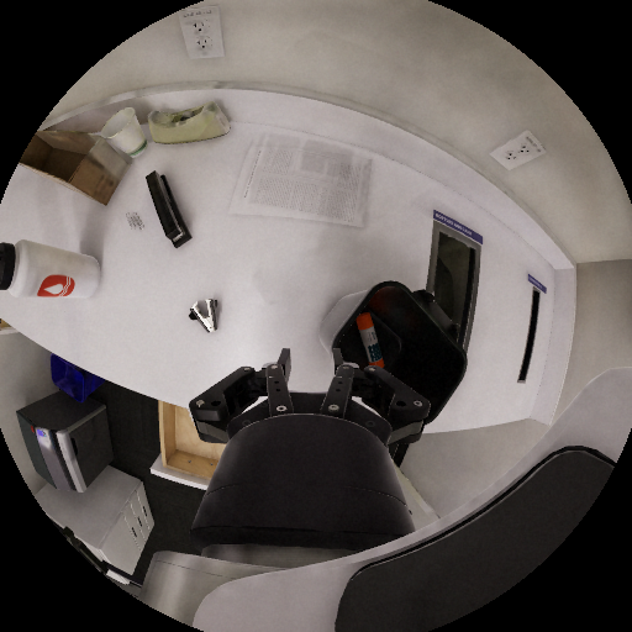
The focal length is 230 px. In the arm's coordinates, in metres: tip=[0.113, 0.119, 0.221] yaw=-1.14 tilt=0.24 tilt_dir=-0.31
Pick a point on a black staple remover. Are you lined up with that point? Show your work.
Black staple remover: at (211, 319)
Spot straight below the gripper: (295, 332)
Offset right in the image ≈ -0.141 m
Offset up in the image ≈ 0.026 m
Image right, in the arm's axes = (cos(yaw), sin(yaw)) = (cos(-1.14), sin(-1.14)) = (0.418, -0.909)
Image up, in the arm's axes = (-sin(yaw), cos(yaw)) = (0.909, 0.418)
Move = offset right × image right + offset up × image up = -0.141 × (0.418, -0.909) + 0.026 × (0.909, 0.418) = (-0.035, 0.139) m
Target = tip + move = (0.113, 0.119) + (-0.035, 0.139) = (0.078, 0.258) m
Length of the move = √((-0.035)² + 0.139²) = 0.143 m
Lined up (within 0.02 m)? 0.143 ≥ 0.02, so no
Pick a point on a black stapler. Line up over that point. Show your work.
Black stapler: at (180, 237)
Spot straight below the gripper: (295, 332)
Offset right in the image ≈ -0.207 m
Offset up in the image ≈ 0.171 m
Image right, in the arm's axes = (cos(yaw), sin(yaw)) = (cos(-1.14), sin(-1.14)) = (0.418, -0.909)
Image up, in the arm's axes = (-sin(yaw), cos(yaw)) = (0.909, 0.418)
Move = offset right × image right + offset up × image up = -0.207 × (0.418, -0.909) + 0.171 × (0.909, 0.418) = (0.069, 0.260) m
Target = tip + move = (0.113, 0.119) + (0.069, 0.260) = (0.182, 0.379) m
Length of the move = √(0.069² + 0.260²) = 0.269 m
Lined up to begin with (within 0.02 m)? 0.269 ≥ 0.02, so no
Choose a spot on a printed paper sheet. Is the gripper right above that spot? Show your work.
Printed paper sheet: at (285, 184)
Spot straight below the gripper: (295, 332)
Offset right in the image ≈ -0.020 m
Offset up in the image ≈ 0.273 m
Image right, in the arm's axes = (cos(yaw), sin(yaw)) = (cos(-1.14), sin(-1.14)) = (0.418, -0.909)
Image up, in the arm's axes = (-sin(yaw), cos(yaw)) = (0.909, 0.418)
Move = offset right × image right + offset up × image up = -0.020 × (0.418, -0.909) + 0.273 × (0.909, 0.418) = (0.240, 0.132) m
Target = tip + move = (0.113, 0.119) + (0.240, 0.132) = (0.353, 0.251) m
Length of the move = √(0.240² + 0.132²) = 0.274 m
Lined up (within 0.02 m)? 0.274 ≥ 0.02, so no
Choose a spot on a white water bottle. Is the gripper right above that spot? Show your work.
White water bottle: at (61, 274)
Spot straight below the gripper: (295, 332)
Offset right in the image ≈ -0.411 m
Offset up in the image ≈ 0.109 m
Image right, in the arm's axes = (cos(yaw), sin(yaw)) = (cos(-1.14), sin(-1.14)) = (0.418, -0.909)
Image up, in the arm's axes = (-sin(yaw), cos(yaw)) = (0.909, 0.418)
Move = offset right × image right + offset up × image up = -0.411 × (0.418, -0.909) + 0.109 × (0.909, 0.418) = (-0.073, 0.419) m
Target = tip + move = (0.113, 0.119) + (-0.073, 0.419) = (0.040, 0.538) m
Length of the move = √((-0.073)² + 0.419²) = 0.425 m
Lined up (within 0.02 m)? 0.425 ≥ 0.02, so no
